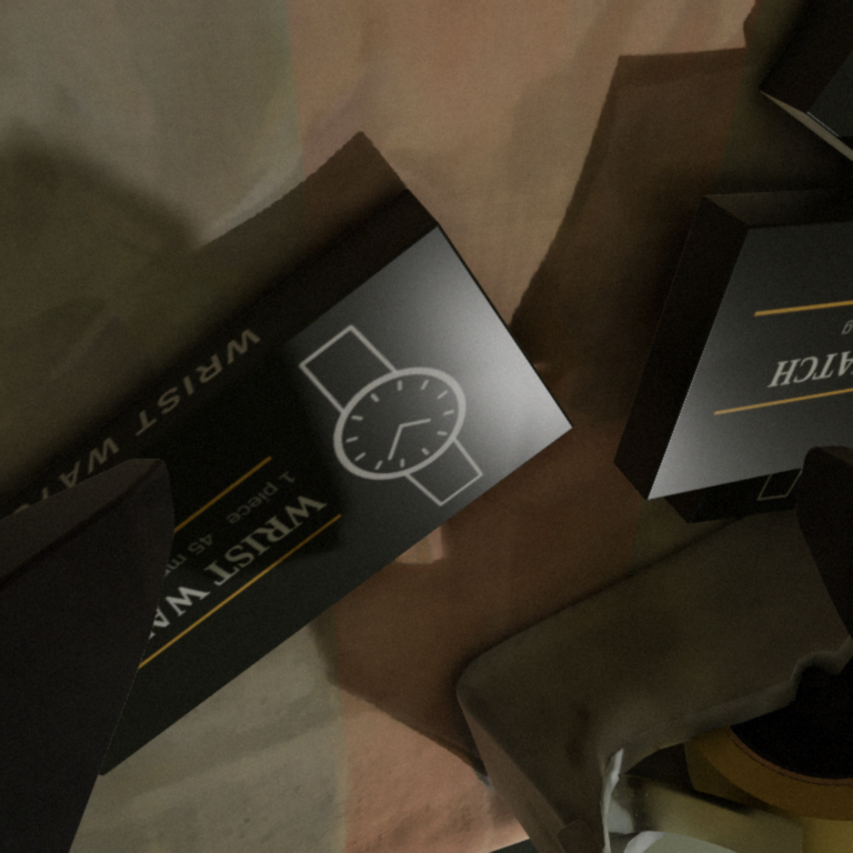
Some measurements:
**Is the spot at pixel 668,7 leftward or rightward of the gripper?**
right

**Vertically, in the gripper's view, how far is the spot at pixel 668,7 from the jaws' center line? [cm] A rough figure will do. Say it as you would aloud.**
six centimetres up

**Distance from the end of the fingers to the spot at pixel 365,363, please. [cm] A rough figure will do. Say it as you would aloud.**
twelve centimetres

